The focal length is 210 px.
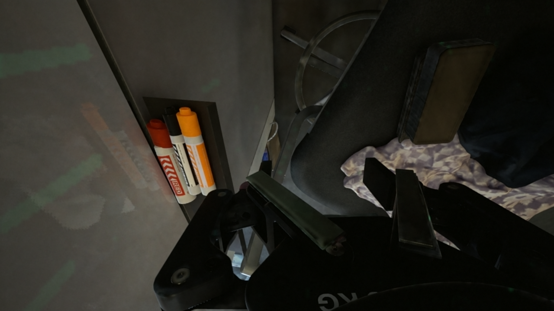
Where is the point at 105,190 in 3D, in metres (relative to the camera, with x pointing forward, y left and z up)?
(0.182, 0.148, -0.030)

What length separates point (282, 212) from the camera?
0.087 meters

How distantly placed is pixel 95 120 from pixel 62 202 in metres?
0.064

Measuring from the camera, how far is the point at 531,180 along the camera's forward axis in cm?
28.8

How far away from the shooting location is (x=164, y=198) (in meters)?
0.264

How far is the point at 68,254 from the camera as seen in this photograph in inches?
6.14

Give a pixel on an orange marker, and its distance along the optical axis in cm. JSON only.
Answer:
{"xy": [199, 148], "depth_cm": 22.6}

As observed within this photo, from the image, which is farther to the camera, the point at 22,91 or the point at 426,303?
the point at 22,91

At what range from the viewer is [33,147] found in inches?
5.16

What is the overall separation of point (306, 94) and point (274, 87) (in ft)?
0.565

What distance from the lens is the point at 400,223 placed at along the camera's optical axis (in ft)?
0.242

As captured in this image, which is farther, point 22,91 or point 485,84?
point 485,84

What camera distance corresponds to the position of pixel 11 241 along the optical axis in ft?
0.407

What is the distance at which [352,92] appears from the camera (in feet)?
1.036

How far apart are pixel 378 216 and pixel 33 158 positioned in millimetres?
202

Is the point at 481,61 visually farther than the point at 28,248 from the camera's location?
Yes

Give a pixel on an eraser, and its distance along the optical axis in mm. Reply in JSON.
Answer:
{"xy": [436, 88], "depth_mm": 244}

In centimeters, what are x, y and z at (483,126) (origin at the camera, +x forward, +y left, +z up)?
(27.6, -26.9, 3.8)

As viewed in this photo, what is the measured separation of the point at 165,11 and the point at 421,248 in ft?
1.019
